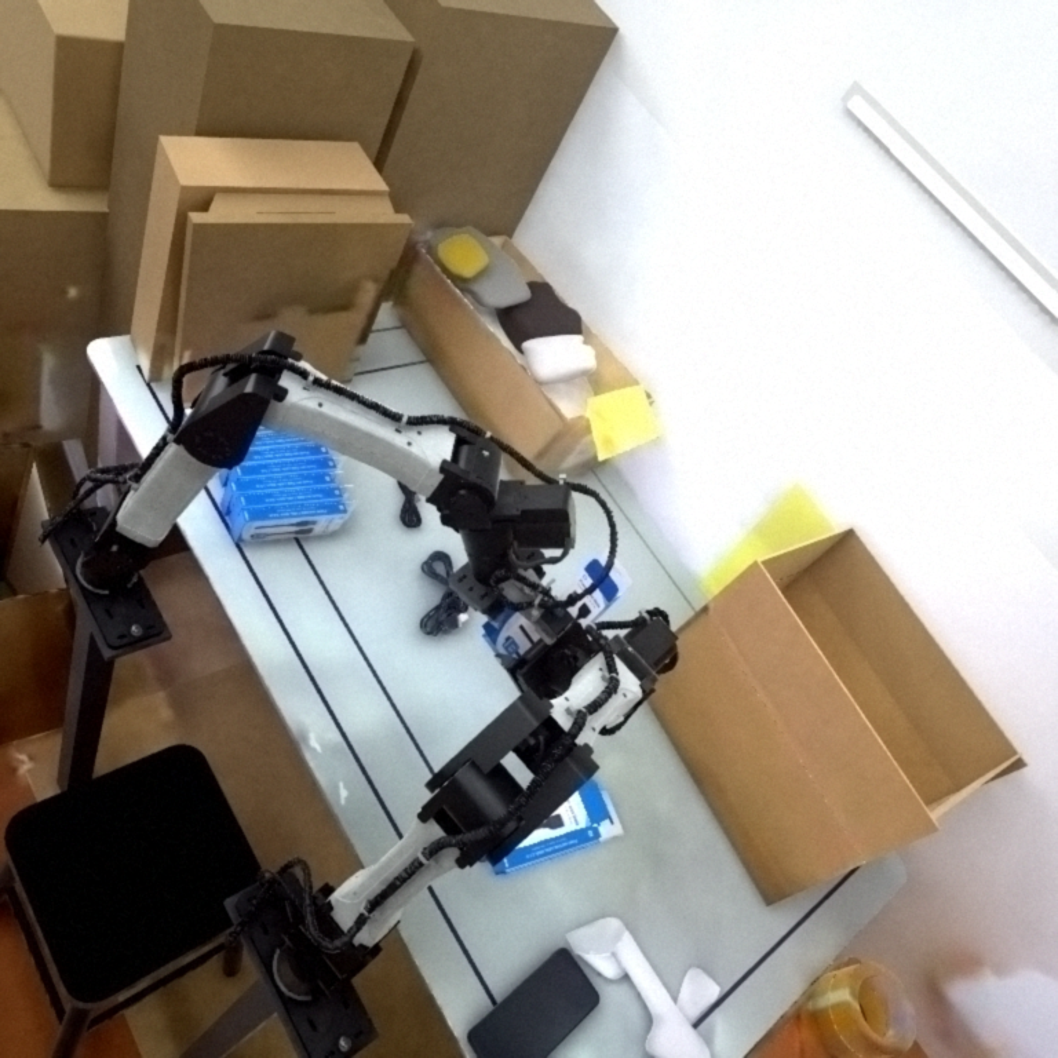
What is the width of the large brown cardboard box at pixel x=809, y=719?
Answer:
0.407m.
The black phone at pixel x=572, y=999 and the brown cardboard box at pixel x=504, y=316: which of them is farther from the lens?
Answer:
The brown cardboard box.
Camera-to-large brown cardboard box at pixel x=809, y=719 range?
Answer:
1.193m.
